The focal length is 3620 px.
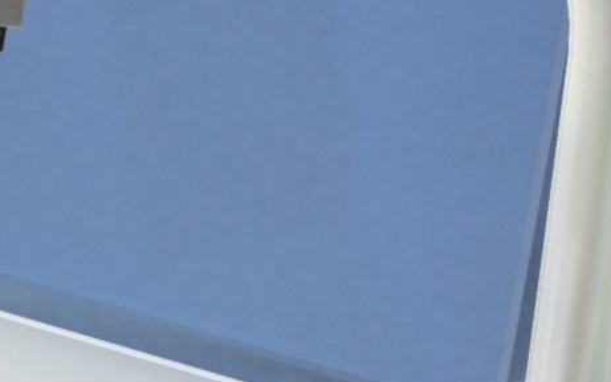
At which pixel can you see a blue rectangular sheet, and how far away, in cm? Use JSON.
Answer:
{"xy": [163, 108], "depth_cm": 43.3}

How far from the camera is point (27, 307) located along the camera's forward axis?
17.75 inches

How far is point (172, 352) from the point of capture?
0.443 m

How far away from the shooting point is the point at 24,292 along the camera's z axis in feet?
1.478

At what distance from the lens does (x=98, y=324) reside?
44.7 centimetres

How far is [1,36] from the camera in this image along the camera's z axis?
1.246 ft

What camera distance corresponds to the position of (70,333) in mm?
450

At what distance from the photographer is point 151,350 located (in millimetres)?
444
